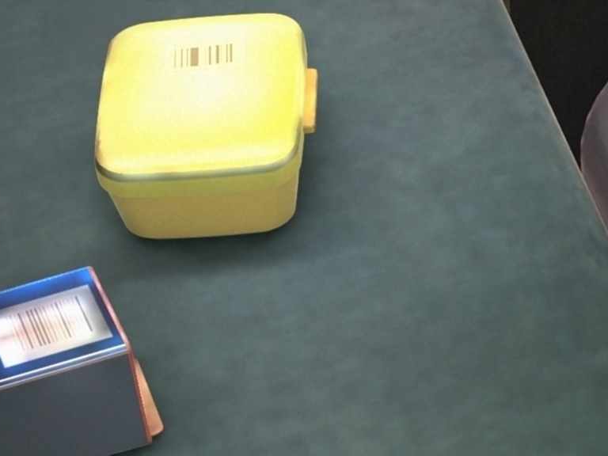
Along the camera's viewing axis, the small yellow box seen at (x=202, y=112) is 96.7 cm out.
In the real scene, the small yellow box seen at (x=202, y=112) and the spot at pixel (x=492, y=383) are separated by 15.5 cm, point to point.
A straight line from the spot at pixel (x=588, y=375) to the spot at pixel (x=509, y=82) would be 16.9 cm long.
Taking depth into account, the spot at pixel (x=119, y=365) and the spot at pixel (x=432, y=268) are 13.5 cm apart.
